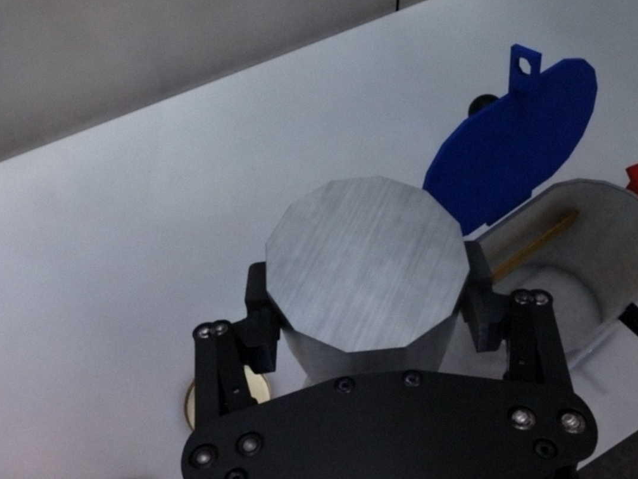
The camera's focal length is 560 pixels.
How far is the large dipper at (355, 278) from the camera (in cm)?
15.9
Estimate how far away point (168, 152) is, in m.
0.558
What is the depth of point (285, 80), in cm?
60.9
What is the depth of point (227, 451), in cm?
12.2
